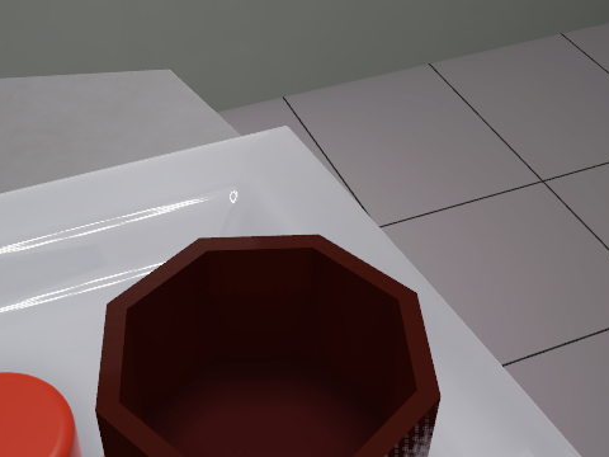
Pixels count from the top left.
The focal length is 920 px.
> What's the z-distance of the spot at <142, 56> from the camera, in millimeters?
About 1440 mm
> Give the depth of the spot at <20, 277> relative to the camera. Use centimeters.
About 19.8 cm
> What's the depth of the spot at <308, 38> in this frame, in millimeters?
About 1552 mm
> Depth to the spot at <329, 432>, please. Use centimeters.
About 7.2 cm
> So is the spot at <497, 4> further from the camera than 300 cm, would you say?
Nope
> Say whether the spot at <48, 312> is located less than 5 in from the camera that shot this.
Nope
